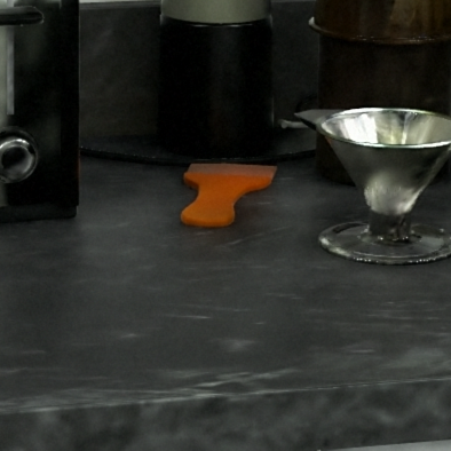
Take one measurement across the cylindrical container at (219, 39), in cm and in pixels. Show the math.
True span ≈ 8.7 cm
Endpoints: (160, 39), (272, 39)
Span in the image = 272 - 160 = 112 px
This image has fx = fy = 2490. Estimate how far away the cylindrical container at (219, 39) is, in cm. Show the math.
Depth = focal length * true span / span in the image = 2490 * 8.7 / 112 = 193.4 cm
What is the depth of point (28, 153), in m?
1.718
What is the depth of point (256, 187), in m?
1.841
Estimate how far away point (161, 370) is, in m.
1.464
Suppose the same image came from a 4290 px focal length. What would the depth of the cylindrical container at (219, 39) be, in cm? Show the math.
Depth = focal length * true span / span in the image = 4290 * 8.7 / 112 = 333.2 cm
